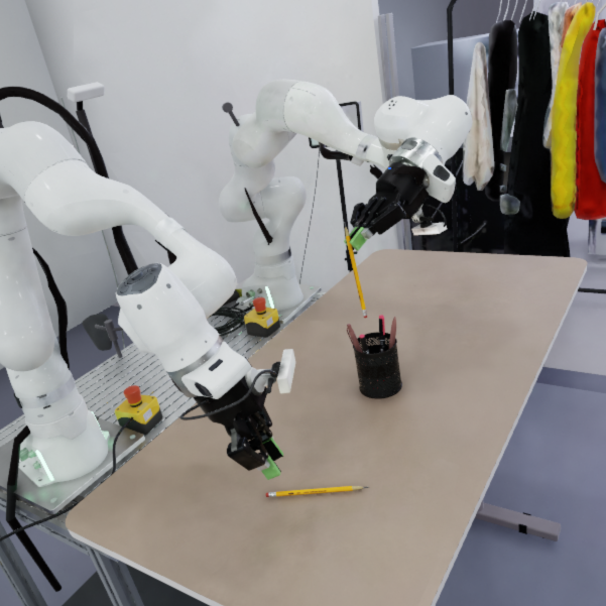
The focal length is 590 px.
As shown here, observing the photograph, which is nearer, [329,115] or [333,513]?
[333,513]

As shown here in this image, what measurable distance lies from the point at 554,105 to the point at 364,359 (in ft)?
6.06

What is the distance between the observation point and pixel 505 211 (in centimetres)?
271.8

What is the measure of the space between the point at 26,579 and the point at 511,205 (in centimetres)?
234.2

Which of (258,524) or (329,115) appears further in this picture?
(329,115)

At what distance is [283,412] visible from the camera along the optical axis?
44.19 inches

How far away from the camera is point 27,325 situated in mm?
1044

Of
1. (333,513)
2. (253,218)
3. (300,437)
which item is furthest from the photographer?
(253,218)

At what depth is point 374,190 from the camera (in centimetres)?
283.9

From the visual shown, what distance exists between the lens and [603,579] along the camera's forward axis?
166.5 centimetres

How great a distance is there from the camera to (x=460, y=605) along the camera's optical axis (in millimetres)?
1668

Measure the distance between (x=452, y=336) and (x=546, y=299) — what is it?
0.26 metres

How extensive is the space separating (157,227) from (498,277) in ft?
3.07

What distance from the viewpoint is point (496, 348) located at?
1197mm

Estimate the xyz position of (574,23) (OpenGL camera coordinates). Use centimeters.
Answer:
(103.2, 106.2, -225.3)

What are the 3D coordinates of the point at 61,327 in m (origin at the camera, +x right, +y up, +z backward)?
(-0.492, -0.049, -1.200)

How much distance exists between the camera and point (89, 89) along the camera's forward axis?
1.34 m
